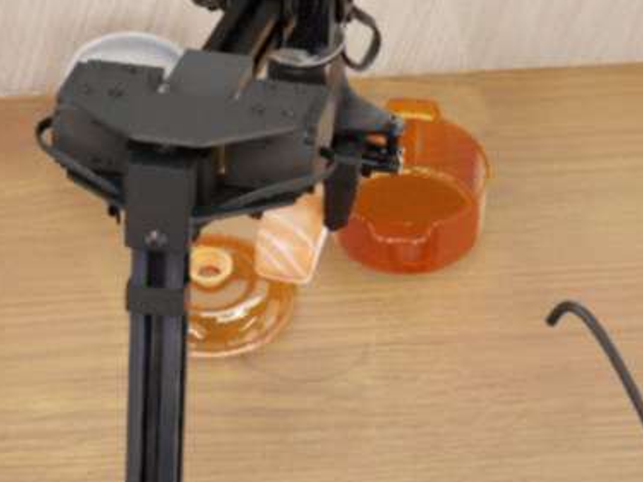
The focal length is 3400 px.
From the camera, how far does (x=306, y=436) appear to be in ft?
5.456

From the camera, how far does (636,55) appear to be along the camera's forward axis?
1851mm

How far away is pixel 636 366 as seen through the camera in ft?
5.562

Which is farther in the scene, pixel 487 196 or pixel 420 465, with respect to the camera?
pixel 487 196

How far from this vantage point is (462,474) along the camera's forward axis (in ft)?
5.399

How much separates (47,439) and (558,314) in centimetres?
50.0

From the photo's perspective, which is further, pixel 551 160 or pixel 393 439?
pixel 551 160

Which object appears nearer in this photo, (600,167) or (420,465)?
(420,465)

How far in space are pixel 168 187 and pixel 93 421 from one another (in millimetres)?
422

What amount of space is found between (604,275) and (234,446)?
0.220 metres

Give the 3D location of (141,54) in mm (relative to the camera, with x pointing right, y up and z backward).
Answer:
(-94, 98, -1786)

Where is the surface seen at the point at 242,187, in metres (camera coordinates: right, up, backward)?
(-0.030, 0.020, -1.291)

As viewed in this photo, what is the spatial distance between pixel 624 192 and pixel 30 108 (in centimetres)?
32.2

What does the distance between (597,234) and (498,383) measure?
11.8cm

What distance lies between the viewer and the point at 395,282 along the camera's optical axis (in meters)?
1.737

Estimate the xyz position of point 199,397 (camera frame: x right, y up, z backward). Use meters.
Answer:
(-0.060, -0.077, -1.681)

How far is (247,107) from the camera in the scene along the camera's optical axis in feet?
4.226

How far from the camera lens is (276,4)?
1441mm

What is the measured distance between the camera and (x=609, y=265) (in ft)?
5.725

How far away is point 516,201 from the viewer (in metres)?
1.778

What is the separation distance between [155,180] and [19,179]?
53.4cm
